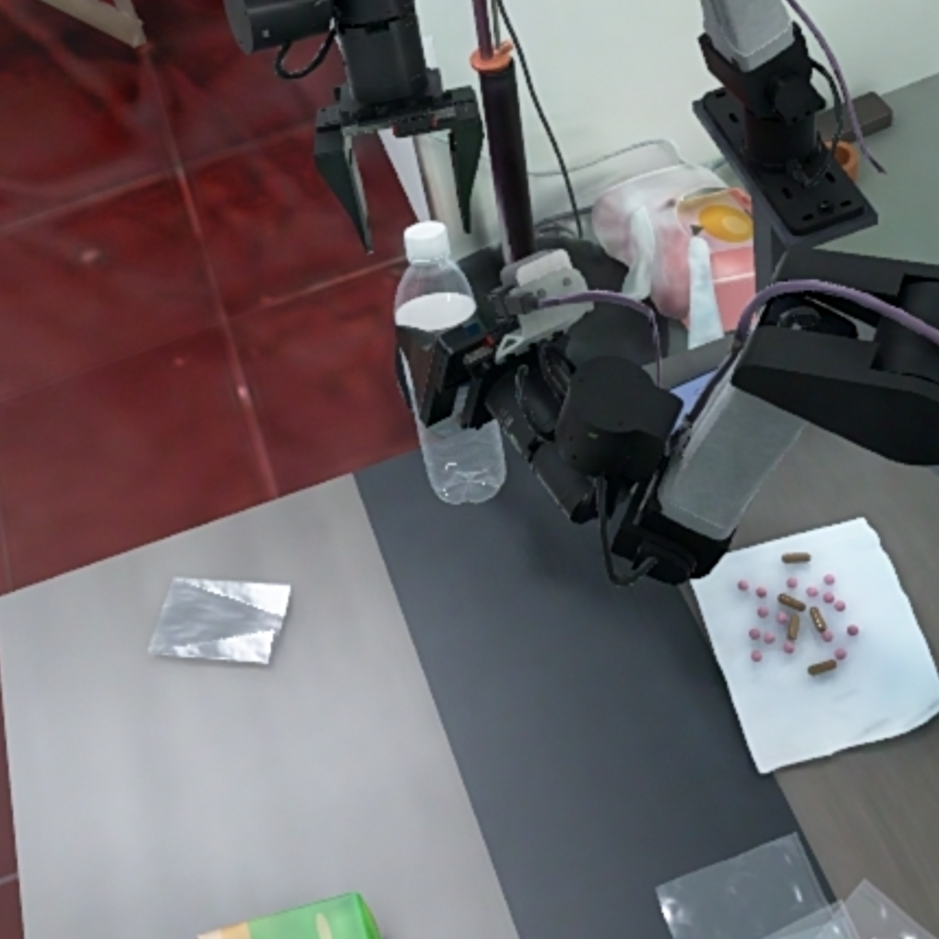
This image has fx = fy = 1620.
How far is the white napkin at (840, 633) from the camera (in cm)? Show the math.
Real span ≈ 14.0 cm
Opposite edges: (725, 675), (910, 608)
Span in pixels = √((910 − 725)² + (675 − 608)²) = 197 px
Distance = focal length × real span / span in pixels = 1620 × 14.0 / 197 = 115.1 cm
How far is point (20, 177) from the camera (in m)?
2.87
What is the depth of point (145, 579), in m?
1.29
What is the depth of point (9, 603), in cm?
130.3
